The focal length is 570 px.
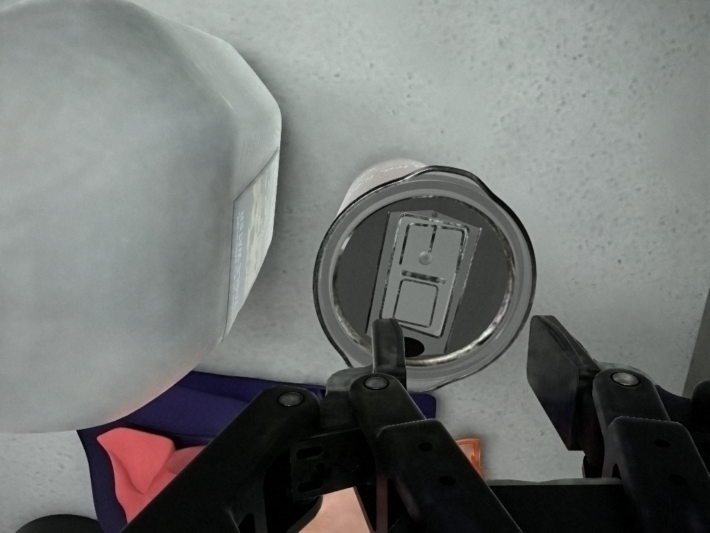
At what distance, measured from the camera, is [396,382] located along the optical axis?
12.3 centimetres

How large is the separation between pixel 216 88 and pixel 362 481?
141 mm

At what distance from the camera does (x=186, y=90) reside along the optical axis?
17.4 cm

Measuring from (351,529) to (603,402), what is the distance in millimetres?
297

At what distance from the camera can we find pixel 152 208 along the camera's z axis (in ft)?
0.52

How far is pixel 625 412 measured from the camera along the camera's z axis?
109 mm

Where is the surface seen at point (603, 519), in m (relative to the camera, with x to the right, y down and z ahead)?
(0.038, 0.039, 0.086)

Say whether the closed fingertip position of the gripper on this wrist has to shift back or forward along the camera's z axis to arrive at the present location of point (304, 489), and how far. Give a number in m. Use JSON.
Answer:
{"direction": "back", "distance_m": 0.053}

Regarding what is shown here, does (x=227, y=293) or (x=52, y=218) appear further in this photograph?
(x=227, y=293)

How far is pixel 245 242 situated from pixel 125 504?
0.779 ft

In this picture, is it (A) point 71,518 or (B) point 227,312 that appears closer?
(B) point 227,312

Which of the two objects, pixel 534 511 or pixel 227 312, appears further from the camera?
pixel 227 312

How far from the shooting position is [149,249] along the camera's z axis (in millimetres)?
161

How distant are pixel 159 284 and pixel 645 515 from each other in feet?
0.44

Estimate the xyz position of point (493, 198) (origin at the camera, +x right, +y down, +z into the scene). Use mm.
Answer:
(52, -26, 214)

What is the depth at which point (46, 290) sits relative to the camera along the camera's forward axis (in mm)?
146

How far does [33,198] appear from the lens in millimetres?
140

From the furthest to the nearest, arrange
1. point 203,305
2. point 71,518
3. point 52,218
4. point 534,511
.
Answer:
point 71,518, point 203,305, point 52,218, point 534,511

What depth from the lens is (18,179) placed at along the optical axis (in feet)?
0.45

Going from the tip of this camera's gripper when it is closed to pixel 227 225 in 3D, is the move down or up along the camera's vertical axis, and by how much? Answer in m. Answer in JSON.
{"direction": "up", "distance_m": 0.038}

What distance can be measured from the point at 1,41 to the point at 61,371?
88 millimetres

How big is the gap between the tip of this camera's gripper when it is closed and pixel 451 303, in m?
0.06

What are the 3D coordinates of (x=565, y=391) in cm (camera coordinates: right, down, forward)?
(5.2, 3.1, 13.9)

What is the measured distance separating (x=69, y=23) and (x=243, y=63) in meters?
0.15

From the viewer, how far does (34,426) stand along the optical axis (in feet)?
0.58

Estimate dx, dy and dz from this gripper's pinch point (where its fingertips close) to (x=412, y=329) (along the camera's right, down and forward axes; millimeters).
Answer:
(-8, 2, 62)

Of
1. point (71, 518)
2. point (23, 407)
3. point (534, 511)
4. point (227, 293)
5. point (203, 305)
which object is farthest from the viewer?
point (71, 518)
